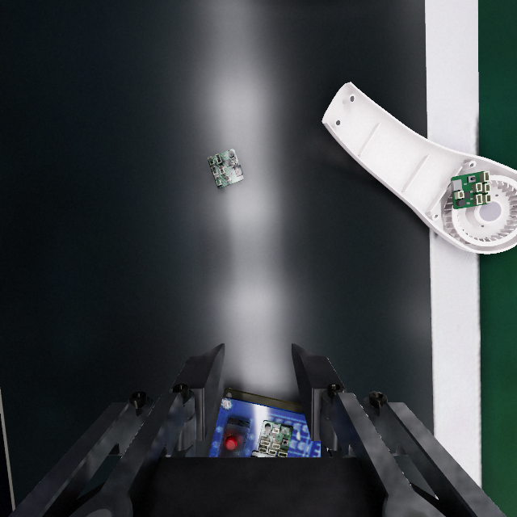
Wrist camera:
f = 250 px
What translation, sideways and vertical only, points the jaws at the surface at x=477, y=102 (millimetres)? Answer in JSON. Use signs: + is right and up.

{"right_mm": 174, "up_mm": 176}

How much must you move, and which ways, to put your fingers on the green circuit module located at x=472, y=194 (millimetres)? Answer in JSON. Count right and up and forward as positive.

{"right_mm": 157, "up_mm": 100, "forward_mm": 36}

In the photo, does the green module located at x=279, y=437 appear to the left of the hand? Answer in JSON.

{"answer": false}

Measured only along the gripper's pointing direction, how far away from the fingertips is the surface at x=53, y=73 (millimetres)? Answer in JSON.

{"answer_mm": 54}

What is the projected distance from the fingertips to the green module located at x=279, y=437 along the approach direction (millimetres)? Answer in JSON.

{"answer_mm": 37}

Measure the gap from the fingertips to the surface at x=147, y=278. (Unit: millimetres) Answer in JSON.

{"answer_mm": 113}

